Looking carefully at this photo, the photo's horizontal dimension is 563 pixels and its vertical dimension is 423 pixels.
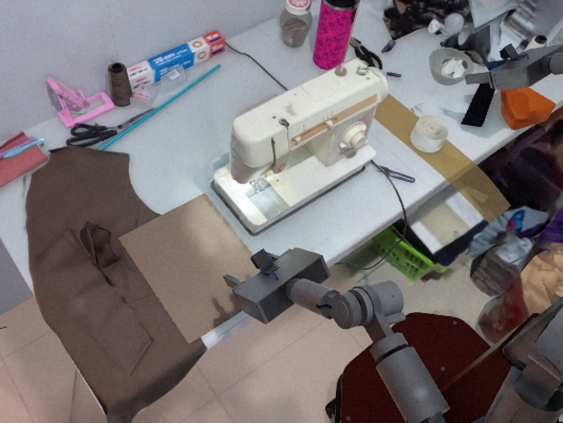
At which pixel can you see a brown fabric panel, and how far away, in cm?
[120,325], 113.4 cm

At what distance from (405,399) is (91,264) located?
0.759 m

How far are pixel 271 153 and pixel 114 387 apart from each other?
0.550 metres

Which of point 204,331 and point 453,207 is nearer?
point 204,331

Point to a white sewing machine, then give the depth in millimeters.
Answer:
(315,142), 1299 millimeters

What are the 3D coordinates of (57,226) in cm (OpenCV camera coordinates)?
(-50.4, 3.4, 124.2)

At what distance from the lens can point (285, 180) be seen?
129.2 centimetres

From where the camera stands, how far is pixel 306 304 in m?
0.843

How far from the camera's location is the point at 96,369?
3.548ft

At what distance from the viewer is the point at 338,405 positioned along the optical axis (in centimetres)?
162.1

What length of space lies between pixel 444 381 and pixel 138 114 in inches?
44.27

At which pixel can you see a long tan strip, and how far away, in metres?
(464,171), 1.443 metres

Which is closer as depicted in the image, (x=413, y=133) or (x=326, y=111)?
(x=326, y=111)

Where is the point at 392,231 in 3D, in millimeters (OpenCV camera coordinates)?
(399, 70, 1992)

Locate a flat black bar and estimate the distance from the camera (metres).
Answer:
(480, 107), 1.554 metres

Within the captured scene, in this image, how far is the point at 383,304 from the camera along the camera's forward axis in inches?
31.37

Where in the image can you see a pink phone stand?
(72, 123)

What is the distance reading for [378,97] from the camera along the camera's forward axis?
1.233 metres

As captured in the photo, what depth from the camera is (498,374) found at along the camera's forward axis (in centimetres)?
112.7

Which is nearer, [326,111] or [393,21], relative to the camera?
[326,111]

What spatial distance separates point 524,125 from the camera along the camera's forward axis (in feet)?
5.049

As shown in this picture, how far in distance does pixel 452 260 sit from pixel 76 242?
1217mm

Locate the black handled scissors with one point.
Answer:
(367, 58)
